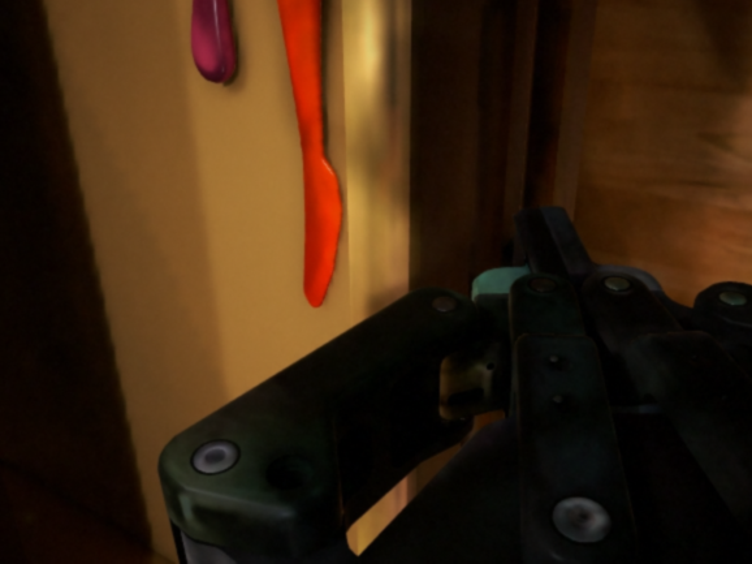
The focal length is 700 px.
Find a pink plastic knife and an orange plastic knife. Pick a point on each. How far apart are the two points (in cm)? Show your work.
Pink plastic knife: at (211, 60), depth ~ 31.0 cm
Orange plastic knife: at (319, 193), depth ~ 31.6 cm
Offset across the image ~ 7.5 cm
Depth offset = 31.6 - 31.0 = 0.6 cm
Distance = sqrt(offset across the image**2 + depth offset**2) = sqrt(7.5**2 + 0.6**2) = 7.5 cm
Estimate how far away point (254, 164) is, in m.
0.336
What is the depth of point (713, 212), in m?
0.964
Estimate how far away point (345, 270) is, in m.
0.330
